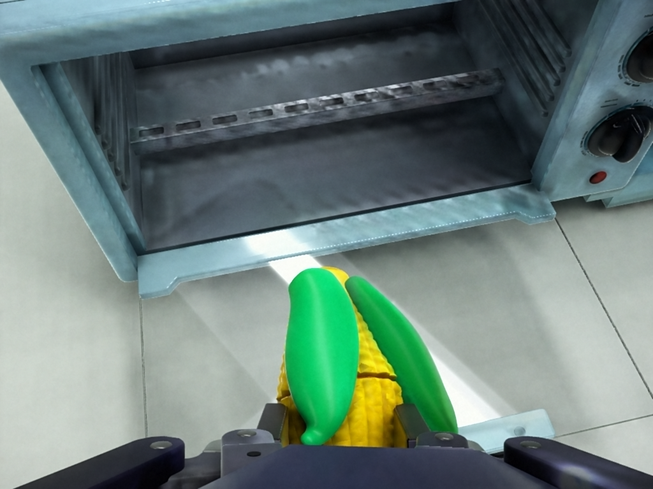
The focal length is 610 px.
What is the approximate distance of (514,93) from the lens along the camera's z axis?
1.242 feet

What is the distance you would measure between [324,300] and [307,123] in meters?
0.22

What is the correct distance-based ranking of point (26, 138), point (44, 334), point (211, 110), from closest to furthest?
1. point (44, 334)
2. point (211, 110)
3. point (26, 138)

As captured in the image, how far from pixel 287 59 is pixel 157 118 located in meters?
0.10

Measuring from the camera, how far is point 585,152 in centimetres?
34.3

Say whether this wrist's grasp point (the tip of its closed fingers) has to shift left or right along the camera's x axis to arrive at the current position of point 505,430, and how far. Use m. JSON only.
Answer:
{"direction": "right", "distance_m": 0.080}

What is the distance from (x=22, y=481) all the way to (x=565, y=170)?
0.35m

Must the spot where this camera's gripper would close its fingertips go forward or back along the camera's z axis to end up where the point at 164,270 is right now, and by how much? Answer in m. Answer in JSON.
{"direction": "forward", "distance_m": 0.159}

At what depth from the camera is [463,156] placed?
38.2 cm

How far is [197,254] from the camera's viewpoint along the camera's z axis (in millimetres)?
347

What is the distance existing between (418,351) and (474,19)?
0.998 feet

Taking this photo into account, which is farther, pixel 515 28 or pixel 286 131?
pixel 286 131

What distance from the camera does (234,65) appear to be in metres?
0.43

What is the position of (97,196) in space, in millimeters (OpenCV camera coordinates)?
(-109, -23, 289)

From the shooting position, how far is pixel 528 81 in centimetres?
35.4

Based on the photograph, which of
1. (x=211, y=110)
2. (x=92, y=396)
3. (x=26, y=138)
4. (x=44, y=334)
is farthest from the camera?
(x=26, y=138)

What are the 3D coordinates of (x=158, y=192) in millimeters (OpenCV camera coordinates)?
(-103, -32, 371)

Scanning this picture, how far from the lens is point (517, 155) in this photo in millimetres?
382

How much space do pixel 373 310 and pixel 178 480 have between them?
0.09 meters

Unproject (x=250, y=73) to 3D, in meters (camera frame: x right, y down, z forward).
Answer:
(-0.053, -0.121, 0.429)

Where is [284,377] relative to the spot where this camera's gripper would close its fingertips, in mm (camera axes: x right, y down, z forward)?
(-17, -18, 2)

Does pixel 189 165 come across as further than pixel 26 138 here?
No

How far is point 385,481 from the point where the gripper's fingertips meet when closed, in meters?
0.14

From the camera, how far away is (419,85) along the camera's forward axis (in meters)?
0.39

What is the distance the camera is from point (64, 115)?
25.8 cm

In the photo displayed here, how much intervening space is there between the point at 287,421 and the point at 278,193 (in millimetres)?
215

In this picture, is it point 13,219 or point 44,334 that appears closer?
point 44,334
